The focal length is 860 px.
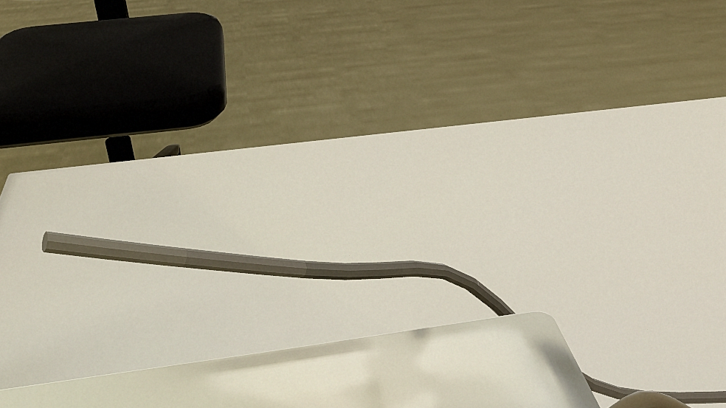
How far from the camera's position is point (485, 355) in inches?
9.95

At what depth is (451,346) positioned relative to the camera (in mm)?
257

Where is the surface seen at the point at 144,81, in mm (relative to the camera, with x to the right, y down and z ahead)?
(-386, -217, 1523)

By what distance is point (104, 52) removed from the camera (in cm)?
163.3

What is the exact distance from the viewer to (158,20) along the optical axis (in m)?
1.788

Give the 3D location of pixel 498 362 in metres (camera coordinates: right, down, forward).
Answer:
(0.039, 0.046, 0.250)

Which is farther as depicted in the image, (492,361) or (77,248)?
(492,361)

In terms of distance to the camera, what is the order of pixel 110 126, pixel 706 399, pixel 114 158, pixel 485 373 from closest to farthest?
pixel 485 373
pixel 706 399
pixel 110 126
pixel 114 158

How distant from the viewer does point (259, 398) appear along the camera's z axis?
24.2 cm

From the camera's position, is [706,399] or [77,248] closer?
[77,248]

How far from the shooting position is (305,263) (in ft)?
0.875

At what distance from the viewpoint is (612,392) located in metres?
0.383

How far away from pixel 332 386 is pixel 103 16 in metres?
1.728

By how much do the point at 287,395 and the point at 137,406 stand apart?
42 millimetres

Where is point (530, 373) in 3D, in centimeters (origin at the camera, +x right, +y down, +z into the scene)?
(4.8, 4.8, 24.5)

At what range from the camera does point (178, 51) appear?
1.637m

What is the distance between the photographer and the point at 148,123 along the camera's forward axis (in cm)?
147.5

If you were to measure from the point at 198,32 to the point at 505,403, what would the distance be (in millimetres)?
1582

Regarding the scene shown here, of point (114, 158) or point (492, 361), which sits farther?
point (114, 158)

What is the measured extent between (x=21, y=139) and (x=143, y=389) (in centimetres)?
132.3

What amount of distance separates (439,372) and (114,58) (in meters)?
1.478

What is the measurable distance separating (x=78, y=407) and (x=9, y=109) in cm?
133.9

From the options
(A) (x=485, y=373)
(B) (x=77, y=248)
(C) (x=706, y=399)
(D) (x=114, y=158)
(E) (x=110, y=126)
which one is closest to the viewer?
(B) (x=77, y=248)
